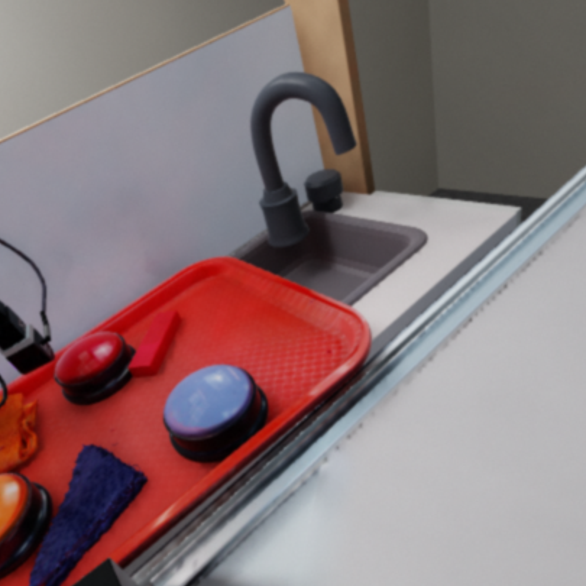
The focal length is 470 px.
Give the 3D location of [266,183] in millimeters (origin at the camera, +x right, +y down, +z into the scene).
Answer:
(-35, -120, 578)

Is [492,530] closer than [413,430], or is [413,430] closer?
[492,530]

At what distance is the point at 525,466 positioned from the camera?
278 millimetres

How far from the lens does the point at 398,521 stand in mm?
265

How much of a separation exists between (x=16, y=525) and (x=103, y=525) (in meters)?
0.060

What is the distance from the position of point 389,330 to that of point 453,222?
0.590ft

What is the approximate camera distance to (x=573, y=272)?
418mm

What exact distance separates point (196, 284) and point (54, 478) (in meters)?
0.265

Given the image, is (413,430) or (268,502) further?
(413,430)

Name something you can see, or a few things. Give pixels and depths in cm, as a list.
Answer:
- red block [146, 352]: 43.2 cm
- red button [99, 358]: 41.3 cm
- dark blue folded cloth [94, 498]: 30.3 cm
- dark grey knob [332, 184]: 62.3 cm
- blue button [203, 430]: 30.8 cm

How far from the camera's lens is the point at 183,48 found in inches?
53.12

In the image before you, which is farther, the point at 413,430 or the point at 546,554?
the point at 413,430

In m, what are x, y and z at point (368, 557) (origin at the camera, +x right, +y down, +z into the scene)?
(0.042, 0.153, 0.250)

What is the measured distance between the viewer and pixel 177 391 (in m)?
0.341

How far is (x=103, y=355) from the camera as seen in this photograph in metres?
0.415

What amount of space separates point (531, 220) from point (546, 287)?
0.097 meters

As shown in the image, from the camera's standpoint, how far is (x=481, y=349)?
1.210 ft

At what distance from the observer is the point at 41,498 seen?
316 millimetres
